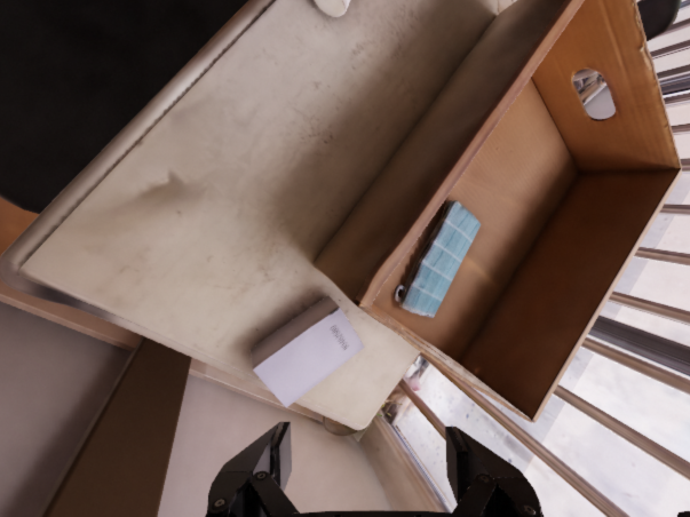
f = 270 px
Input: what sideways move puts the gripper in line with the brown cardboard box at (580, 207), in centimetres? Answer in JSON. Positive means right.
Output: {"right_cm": 30.6}
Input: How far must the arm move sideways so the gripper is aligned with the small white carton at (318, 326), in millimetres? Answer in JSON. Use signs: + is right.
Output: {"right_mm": -42}
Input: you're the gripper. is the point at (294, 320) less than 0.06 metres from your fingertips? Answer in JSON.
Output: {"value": false}
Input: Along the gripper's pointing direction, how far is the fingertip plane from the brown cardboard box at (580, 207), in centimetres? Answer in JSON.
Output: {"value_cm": 20.4}
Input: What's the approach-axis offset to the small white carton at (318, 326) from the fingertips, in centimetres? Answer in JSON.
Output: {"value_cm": 8.2}
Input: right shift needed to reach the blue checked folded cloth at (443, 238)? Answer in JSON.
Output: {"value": true}
